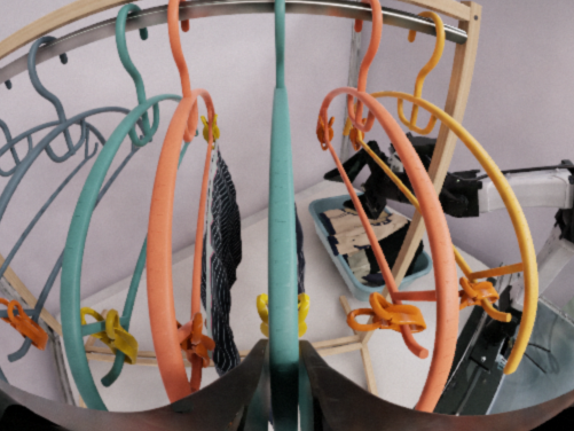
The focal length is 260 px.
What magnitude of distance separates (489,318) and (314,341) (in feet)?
1.547

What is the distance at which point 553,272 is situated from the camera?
0.307 meters

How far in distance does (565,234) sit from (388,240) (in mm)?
441

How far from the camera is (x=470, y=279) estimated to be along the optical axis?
0.142m

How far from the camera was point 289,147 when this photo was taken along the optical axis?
120 millimetres

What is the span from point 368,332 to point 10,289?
0.805m

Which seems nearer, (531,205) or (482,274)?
(482,274)

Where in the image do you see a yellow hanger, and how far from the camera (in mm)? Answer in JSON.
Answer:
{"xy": [496, 175], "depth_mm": 116}

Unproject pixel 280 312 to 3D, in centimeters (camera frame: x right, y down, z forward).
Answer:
(-0.2, 3.2, 8.4)

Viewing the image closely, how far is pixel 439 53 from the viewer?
0.150m

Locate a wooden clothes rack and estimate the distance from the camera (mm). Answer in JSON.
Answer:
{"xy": [465, 51], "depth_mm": 159}

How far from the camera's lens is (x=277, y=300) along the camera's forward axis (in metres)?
0.085

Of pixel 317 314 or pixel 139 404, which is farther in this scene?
pixel 317 314

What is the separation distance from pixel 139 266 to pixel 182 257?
59.8 cm

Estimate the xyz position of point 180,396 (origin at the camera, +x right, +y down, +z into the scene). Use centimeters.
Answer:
(-4.0, 6.7, 7.7)

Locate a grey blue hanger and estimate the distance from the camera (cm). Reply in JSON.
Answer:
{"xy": [97, 135], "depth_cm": 32.7}

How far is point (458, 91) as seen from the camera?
18.3cm

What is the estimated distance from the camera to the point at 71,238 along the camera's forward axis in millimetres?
86

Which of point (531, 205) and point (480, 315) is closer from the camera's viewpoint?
point (531, 205)

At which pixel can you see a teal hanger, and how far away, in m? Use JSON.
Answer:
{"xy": [283, 189], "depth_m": 0.103}

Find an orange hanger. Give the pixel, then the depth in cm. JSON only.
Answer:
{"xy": [166, 172], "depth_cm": 11.0}

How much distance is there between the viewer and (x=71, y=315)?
0.075 meters
